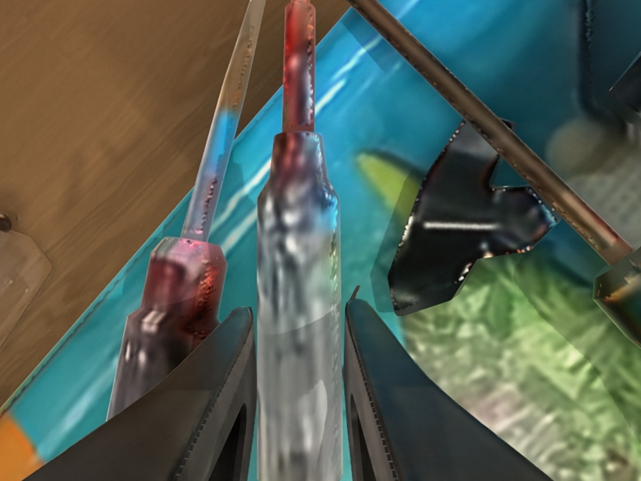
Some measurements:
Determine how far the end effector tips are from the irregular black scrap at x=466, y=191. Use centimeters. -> 5.4 cm.
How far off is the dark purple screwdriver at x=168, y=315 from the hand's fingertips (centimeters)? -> 3.3 cm.
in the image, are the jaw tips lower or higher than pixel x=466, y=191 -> Lower.
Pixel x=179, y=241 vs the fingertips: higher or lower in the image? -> Higher.
